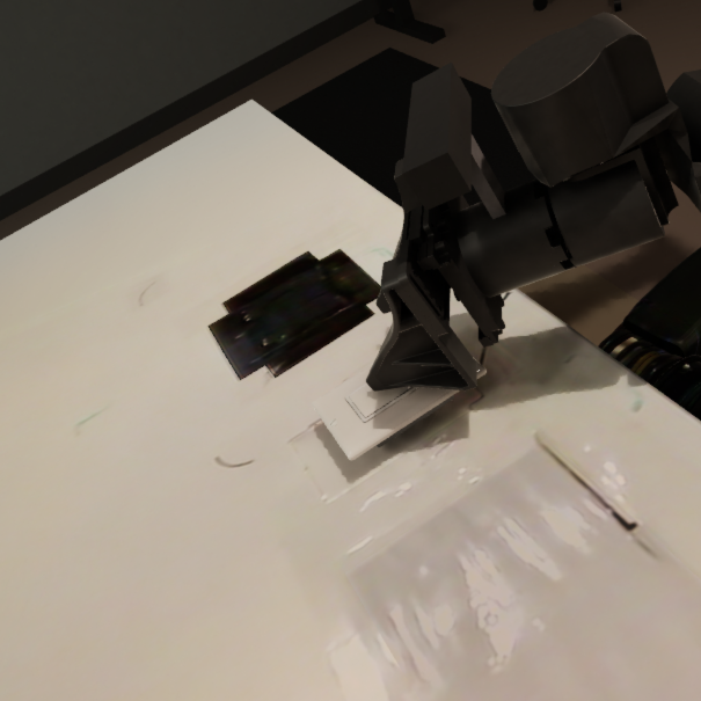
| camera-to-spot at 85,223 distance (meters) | 0.96 |
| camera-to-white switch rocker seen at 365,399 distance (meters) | 0.48 |
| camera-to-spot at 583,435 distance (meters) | 0.43 |
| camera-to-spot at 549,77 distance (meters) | 0.33 |
